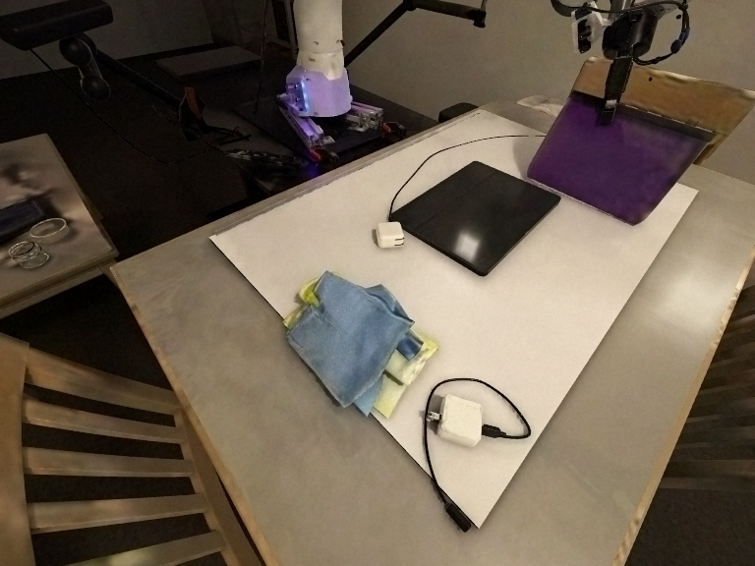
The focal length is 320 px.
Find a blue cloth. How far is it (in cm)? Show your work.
Location: (349, 363)
Endpoints: (318, 378), (389, 290)
Apparent size = sqrt((389 - 318)^2 + (378 - 290)^2) = 113 px
Physical size ≈ 14.8 cm
Distance = focal length * physical size / apparent size = 320 * 14.8 / 113 = 41.9 cm
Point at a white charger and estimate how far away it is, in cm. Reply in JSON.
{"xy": [393, 231], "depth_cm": 57.3}
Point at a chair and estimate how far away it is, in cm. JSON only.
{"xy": [26, 362], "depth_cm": 38.5}
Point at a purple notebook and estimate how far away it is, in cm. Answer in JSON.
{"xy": [640, 162], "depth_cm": 62.5}
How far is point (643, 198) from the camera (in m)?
0.629
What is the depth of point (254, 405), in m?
0.401
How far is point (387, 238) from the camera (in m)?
0.565
